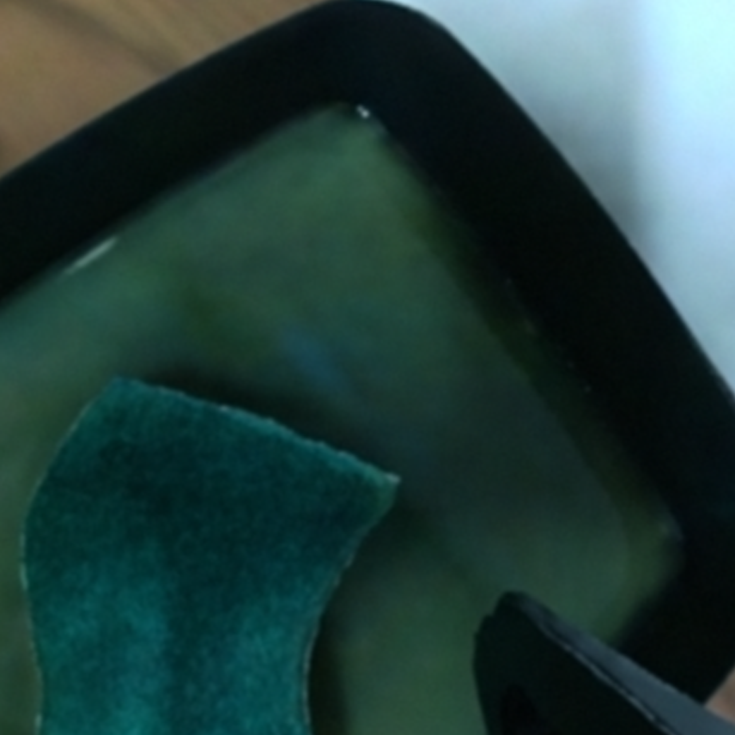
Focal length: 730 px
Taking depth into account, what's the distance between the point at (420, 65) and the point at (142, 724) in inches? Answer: 6.6 inches
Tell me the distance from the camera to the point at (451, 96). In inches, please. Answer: 7.1 inches
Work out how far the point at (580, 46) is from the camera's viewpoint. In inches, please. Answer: 7.2 inches
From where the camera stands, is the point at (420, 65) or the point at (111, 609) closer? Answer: the point at (111, 609)
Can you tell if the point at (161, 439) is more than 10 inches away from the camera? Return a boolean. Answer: false
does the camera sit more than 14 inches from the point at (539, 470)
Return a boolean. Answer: false
